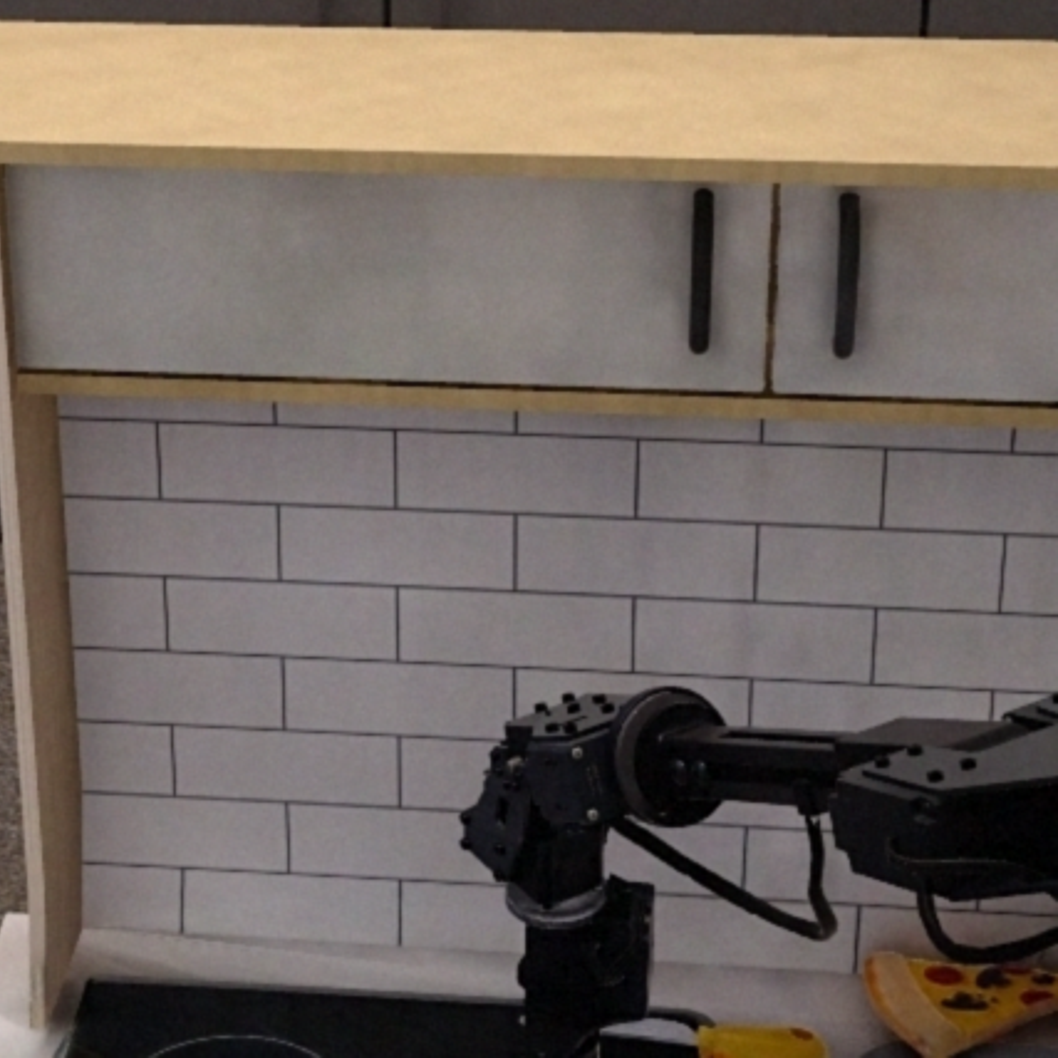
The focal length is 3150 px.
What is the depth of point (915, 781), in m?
0.895
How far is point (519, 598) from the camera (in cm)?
131.5
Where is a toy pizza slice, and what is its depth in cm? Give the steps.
Pixel: (960, 1002)
Edges: (869, 1000), (1030, 1019)
Span in the image = sqrt((1030 - 869)**2 + (1019 - 1000)**2) = 162 px
Real span ~ 6.7 cm
Distance = focal length * real span / span in the image = 3150 * 6.7 / 162 = 130.3 cm
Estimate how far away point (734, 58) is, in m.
1.186
